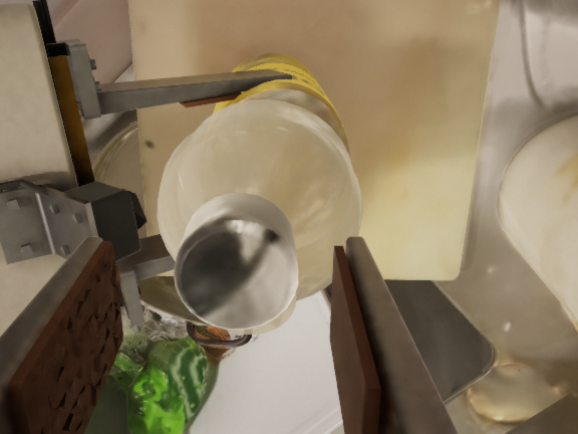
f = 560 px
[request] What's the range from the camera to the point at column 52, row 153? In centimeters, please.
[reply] The depth is 20.0 centimeters.
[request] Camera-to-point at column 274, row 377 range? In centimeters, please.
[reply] 64.5 centimeters or so.
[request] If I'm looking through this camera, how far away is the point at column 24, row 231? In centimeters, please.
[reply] 20.2 centimeters or so.
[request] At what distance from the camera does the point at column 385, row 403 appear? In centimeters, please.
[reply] About 7.9 centimeters from the camera.
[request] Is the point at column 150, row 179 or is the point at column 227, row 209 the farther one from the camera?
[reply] That's the point at column 150, row 179.
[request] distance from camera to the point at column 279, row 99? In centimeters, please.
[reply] Maybe 22.5 centimeters.
